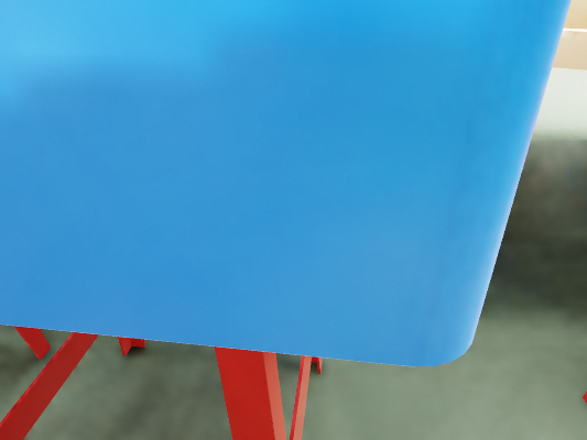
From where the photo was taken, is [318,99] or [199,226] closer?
[318,99]

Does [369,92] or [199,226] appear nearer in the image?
[369,92]

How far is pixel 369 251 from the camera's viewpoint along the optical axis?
0.15 meters

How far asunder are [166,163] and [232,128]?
2.6 cm

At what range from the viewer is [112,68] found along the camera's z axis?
13.1cm

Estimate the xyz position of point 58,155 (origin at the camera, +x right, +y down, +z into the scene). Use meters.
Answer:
(-0.077, -0.021, 0.148)

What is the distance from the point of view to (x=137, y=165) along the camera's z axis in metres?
0.14

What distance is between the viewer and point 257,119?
13.2 centimetres

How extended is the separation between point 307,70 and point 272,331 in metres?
0.10

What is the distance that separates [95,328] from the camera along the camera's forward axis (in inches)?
7.32

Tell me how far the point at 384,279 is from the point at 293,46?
0.08m

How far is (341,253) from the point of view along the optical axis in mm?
150

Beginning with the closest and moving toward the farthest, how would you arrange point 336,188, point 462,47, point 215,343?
point 462,47 → point 336,188 → point 215,343

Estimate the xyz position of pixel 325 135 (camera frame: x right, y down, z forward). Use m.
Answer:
(0.010, -0.025, 0.131)

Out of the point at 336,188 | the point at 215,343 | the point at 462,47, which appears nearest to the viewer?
the point at 462,47

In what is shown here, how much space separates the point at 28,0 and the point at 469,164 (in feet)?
0.44

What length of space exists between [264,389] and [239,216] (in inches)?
9.35

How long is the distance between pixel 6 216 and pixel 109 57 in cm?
7.6

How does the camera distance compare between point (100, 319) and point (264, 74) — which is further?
point (100, 319)

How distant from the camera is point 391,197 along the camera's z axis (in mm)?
138

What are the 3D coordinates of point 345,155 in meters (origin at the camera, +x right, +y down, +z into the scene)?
(0.016, -0.019, 0.133)

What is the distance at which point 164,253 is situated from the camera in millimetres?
161

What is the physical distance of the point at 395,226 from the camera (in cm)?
14.2
